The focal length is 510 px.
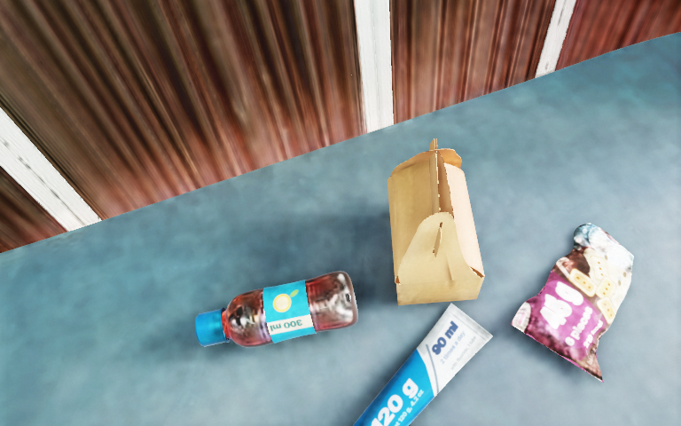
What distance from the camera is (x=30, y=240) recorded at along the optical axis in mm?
787

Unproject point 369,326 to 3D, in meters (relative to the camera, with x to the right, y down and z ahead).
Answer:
(0.030, 0.117, 0.525)

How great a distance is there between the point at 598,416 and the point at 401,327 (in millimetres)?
193

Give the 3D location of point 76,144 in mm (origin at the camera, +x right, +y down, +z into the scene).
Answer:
(-376, -98, 726)

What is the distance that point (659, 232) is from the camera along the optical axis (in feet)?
1.798

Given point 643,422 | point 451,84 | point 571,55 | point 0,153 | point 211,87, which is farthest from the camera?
point 571,55

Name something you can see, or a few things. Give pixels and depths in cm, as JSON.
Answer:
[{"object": "drink bottle", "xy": [266, 320], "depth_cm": 48.5}, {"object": "cardboard gable box", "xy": [445, 274], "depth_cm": 47.9}]

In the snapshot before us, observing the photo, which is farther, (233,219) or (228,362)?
(233,219)

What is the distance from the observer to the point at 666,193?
22.58 inches

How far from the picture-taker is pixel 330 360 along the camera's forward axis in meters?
0.509

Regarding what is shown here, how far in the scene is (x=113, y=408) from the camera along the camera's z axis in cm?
50.6

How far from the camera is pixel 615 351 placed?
0.484 meters

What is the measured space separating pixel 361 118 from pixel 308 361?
66.5cm

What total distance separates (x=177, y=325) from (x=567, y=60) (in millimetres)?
1249

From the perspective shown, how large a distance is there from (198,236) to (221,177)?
346 mm

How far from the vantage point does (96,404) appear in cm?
51.1

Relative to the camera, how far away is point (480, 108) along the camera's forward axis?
67.6cm

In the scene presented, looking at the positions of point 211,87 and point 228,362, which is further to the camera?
point 211,87
